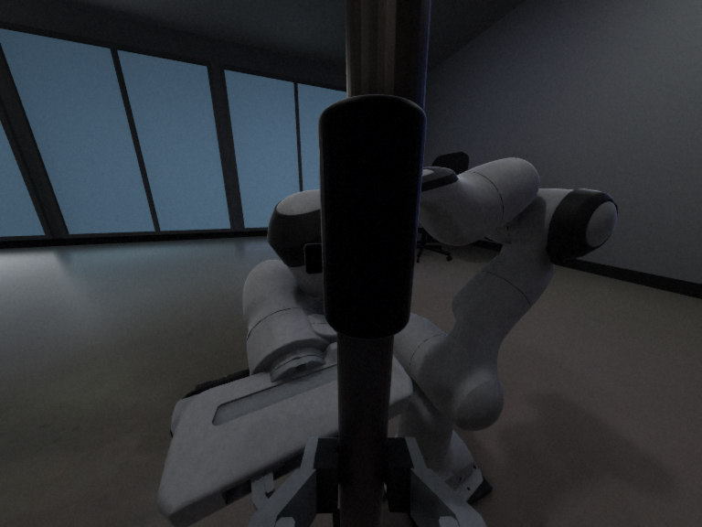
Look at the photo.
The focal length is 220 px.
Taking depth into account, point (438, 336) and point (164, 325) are 137cm apart.
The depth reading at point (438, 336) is 42cm.
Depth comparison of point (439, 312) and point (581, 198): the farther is point (439, 312).
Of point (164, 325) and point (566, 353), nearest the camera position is point (566, 353).
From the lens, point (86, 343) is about 100cm away.
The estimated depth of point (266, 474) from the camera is 15cm.
